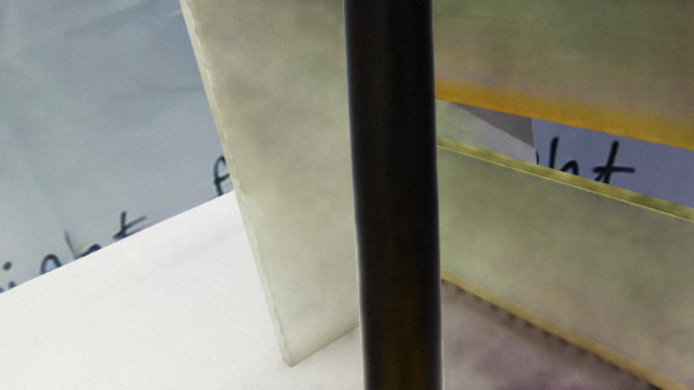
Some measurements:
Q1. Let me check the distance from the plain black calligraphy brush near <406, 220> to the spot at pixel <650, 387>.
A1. It comes to 16.2 inches.

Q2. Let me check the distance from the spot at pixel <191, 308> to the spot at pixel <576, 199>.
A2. They're about 13.2 inches apart.

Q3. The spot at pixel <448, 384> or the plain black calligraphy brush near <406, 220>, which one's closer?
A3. The plain black calligraphy brush near <406, 220> is nearer the lens.

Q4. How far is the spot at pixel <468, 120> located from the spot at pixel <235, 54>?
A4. They're about 7.9 inches apart.

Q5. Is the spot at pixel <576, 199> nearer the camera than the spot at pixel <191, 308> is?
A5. yes

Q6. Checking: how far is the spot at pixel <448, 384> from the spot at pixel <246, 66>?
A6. That's roughly 9.2 inches.

